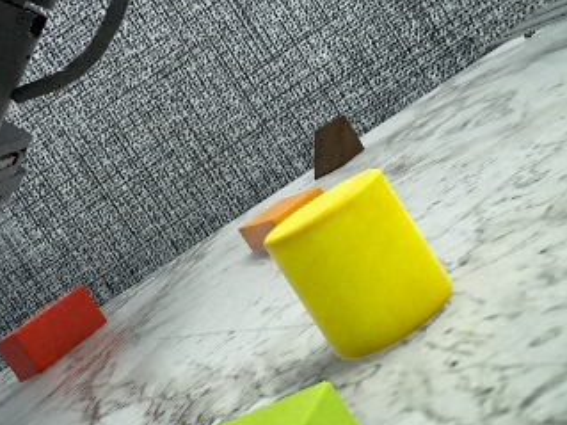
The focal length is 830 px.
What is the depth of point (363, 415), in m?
0.15
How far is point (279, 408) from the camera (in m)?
0.12
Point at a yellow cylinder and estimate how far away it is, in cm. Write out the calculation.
Pixel: (372, 267)
Edges: (316, 199), (406, 337)
Apparent size = √((406 − 316)² + (337 − 199)²) = 165 px
True size ≈ 3.6 cm
Distance from the camera = focal length × true size / apparent size = 830 × 3.6 / 165 = 18.1 cm
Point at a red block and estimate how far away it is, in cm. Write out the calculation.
Pixel: (29, 338)
Edges: (9, 364), (95, 303)
Apparent size = √((95 − 9)² + (364 − 303)²) = 105 px
True size ≈ 6.5 cm
Distance from the camera = focal length × true size / apparent size = 830 × 6.5 / 105 = 51.4 cm
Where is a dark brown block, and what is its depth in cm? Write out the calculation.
Pixel: (336, 143)
Edges: (314, 157), (355, 132)
Apparent size = √((355 − 314)² + (157 − 132)²) = 48 px
True size ≈ 3.2 cm
Distance from the camera = focal length × true size / apparent size = 830 × 3.2 / 48 = 55.3 cm
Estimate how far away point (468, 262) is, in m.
0.19
